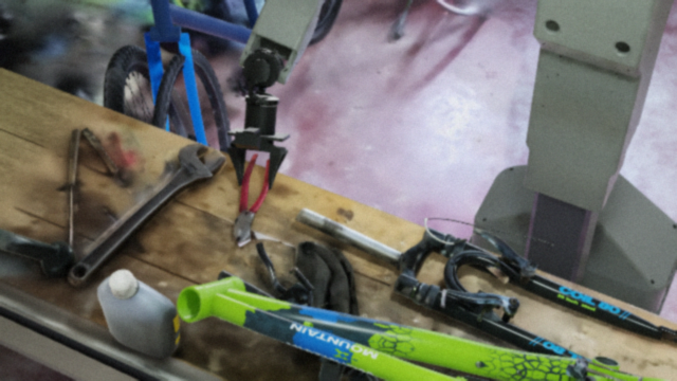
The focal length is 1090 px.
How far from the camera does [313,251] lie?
1913mm

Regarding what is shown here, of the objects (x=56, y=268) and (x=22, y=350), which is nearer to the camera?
(x=56, y=268)

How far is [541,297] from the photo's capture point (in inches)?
72.73

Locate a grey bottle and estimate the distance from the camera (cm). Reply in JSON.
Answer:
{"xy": [150, 322], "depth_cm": 172.5}

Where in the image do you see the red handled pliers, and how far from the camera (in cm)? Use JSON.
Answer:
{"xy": [240, 237], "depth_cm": 194.5}

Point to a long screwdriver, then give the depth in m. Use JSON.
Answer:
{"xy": [72, 157], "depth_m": 2.090}

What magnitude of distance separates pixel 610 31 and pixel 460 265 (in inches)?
17.89

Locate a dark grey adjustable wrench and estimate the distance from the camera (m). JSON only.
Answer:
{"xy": [198, 174], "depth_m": 2.042}

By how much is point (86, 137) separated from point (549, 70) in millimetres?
894

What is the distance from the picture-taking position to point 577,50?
1821mm

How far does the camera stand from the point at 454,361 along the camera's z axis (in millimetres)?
1680

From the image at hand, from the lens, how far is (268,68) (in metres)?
1.940

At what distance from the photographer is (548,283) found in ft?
6.016

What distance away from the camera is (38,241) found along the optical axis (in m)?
1.942

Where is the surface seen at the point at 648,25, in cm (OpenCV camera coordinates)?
(49.0, -26.0, 172.3)

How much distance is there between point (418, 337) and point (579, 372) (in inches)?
9.66

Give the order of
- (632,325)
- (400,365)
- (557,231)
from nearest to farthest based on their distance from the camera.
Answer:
(400,365)
(632,325)
(557,231)

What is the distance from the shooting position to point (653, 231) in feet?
8.579

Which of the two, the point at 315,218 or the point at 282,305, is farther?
the point at 315,218

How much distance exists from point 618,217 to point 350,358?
120.3 centimetres

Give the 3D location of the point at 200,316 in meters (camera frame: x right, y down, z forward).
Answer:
(-0.208, 0.190, 1.643)
